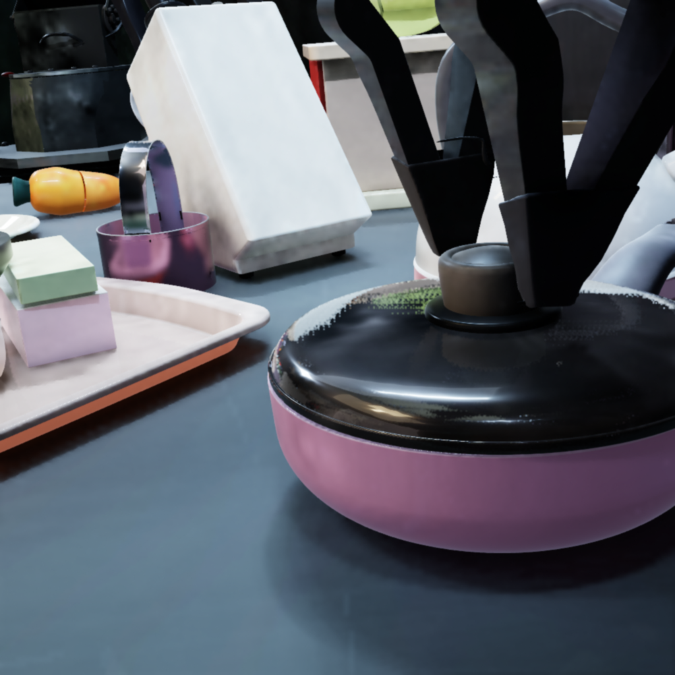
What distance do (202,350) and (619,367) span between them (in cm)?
17.0

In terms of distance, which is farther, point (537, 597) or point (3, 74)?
point (3, 74)

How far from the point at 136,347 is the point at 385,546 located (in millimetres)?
178

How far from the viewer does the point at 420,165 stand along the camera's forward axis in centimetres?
23.6

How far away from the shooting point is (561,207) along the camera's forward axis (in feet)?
0.588

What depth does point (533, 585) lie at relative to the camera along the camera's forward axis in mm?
192

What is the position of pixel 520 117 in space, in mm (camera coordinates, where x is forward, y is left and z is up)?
(165, -34, 41)

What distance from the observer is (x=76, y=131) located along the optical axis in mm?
866

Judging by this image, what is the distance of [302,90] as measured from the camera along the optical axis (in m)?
0.474

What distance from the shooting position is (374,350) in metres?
0.205

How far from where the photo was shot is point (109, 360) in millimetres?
344

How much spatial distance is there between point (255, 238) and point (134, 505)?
21.2cm

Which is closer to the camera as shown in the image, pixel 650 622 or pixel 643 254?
pixel 650 622

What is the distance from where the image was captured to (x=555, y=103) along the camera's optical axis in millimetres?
165

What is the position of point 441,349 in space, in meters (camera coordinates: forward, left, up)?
(0.202, -0.024, -0.003)

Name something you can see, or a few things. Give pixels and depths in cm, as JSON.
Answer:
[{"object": "purple container", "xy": [169, 236], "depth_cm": 41.9}]

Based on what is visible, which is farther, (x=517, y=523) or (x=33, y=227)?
(x=33, y=227)

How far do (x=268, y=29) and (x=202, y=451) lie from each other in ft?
0.955
